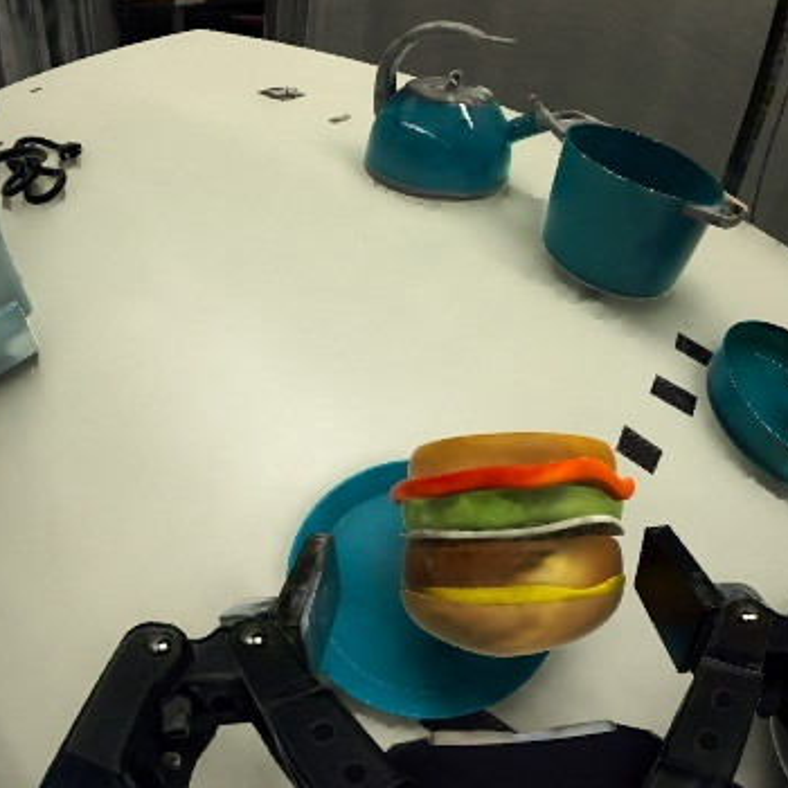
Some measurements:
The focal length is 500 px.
Sideways and up-down adjustment to point the claw at the teal shallow pan at x=773, y=390?
A) right: 7.7 inches, up: 0.1 inches
B) left: 7.7 inches, up: 0.1 inches
A)
Left of the end effector or right of it, where's the black power cord?
A) right
B) left
B)
Left or right: where is the teal pot at x=606, y=215 relative to the jaws?
A) left
B) right
B)
What left/right and up/down correction puts the teal kettle at x=437, y=138 dead ahead of the jaws?
A) left: 0.6 inches, up: 6.4 inches
B) left: 0.6 inches, down: 6.4 inches
A)
Robot, is the spot at x=226, y=489 under 3 inches from your finger tips?
A) No
B) Yes
A)
